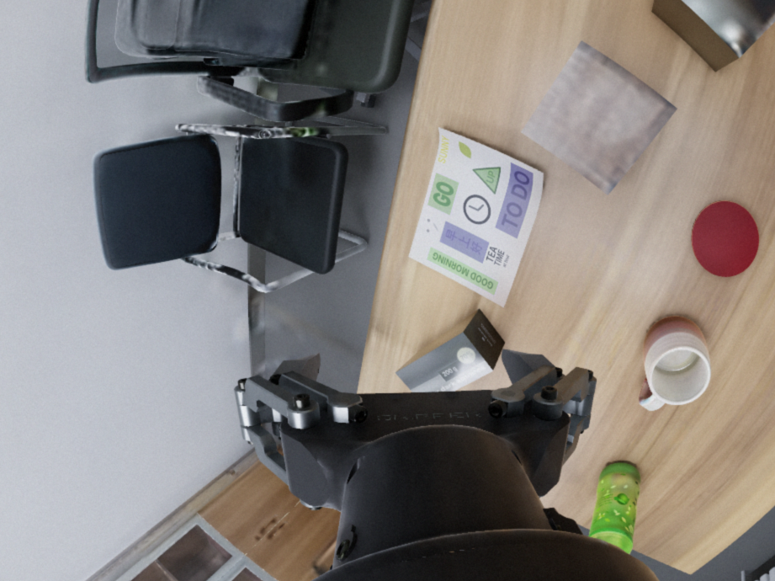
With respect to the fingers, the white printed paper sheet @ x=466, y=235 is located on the right.
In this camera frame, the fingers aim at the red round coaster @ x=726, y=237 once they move up.
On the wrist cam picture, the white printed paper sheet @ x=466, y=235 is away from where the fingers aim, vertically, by seven centimetres up.
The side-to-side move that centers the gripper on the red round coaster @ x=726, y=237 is thirty-six centimetres right.
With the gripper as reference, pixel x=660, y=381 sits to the right.
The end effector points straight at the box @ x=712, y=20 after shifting twenty-six centimetres right and twenty-eight centimetres up.
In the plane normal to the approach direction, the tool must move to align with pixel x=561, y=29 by eighteen centimetres right and thirty-one centimetres up.
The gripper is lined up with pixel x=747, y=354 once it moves forty-three centimetres right and four centimetres down.
